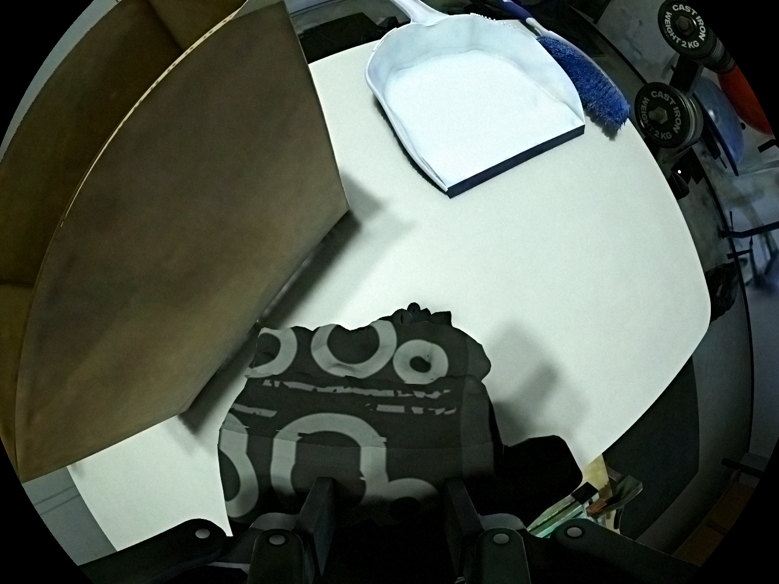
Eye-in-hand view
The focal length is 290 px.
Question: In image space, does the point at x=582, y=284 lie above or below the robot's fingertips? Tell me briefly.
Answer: The point at x=582, y=284 appears above the robot's fingertips in the photo.

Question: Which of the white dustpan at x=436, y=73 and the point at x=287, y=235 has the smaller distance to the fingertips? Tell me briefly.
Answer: The answer is the point at x=287, y=235.

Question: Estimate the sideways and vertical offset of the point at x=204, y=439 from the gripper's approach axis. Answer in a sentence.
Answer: It's 0.204 m to the left and 0.073 m down in the gripper's frame.

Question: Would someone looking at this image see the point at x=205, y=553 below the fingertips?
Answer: Yes.

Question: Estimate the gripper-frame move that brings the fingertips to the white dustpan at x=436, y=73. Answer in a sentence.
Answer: You'd move 0.057 m to the right, 0.360 m up and 0.154 m forward.

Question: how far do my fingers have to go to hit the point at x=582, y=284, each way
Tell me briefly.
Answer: 0.205 m to the right, 0.099 m up and 0.157 m forward.

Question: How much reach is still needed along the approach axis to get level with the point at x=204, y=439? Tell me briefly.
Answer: 0.158 m in the pointing direction.

